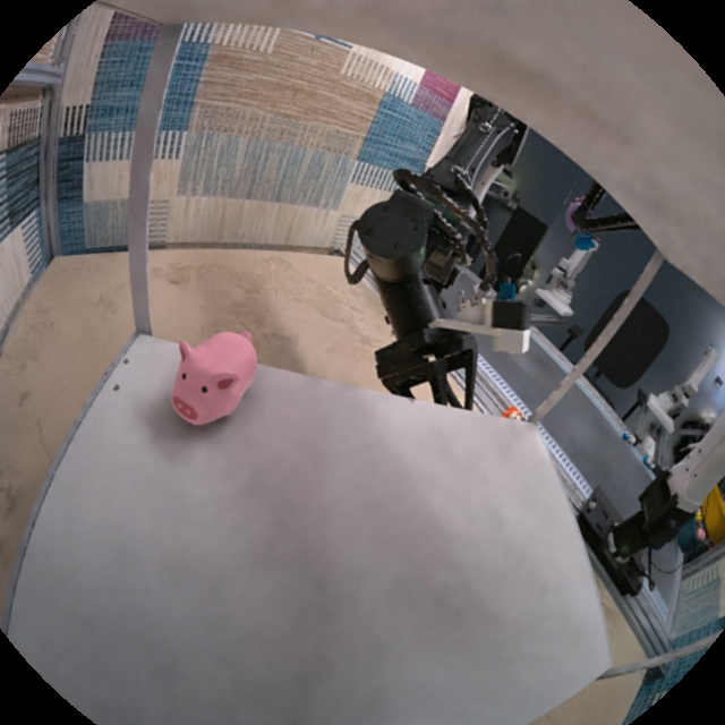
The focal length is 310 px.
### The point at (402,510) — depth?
13 cm

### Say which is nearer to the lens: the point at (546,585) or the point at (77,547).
the point at (77,547)

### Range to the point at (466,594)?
10 cm

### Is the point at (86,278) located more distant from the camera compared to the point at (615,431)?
no

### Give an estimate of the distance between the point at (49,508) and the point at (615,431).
100 cm

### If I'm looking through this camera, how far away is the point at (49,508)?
7 cm

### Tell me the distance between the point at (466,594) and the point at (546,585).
6 cm

